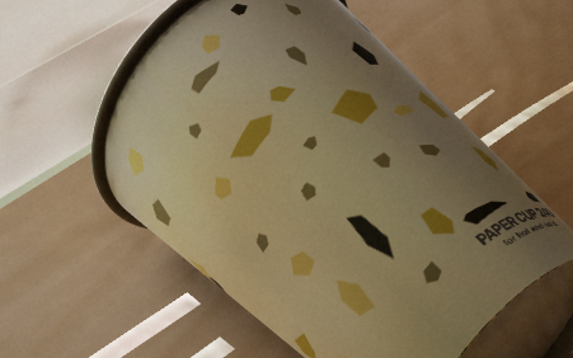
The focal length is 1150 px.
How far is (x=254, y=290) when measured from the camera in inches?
10.56

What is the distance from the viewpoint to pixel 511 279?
0.24 m

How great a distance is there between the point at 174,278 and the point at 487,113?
0.391ft

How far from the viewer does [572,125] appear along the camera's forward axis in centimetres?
36.7

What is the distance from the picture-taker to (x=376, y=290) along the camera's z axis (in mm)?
244

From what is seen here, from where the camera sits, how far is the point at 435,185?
0.25 meters

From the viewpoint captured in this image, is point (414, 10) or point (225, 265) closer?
point (225, 265)

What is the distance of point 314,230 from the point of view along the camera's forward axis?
25.2 centimetres

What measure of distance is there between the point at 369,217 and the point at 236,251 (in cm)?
3.6

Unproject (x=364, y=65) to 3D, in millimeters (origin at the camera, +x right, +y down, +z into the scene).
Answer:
(18, -27, 273)

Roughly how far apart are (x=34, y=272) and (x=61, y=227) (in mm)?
19

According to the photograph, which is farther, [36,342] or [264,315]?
[36,342]

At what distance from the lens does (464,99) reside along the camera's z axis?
0.38 metres

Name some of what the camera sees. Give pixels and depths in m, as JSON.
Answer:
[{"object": "patterned paper cup", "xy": [422, 211], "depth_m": 0.246}]

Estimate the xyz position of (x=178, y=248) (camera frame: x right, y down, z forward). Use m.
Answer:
(-0.027, 0.017, 0.291)

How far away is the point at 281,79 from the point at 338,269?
0.05 metres

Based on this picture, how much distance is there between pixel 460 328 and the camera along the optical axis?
234 millimetres

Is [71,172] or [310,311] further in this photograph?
[71,172]
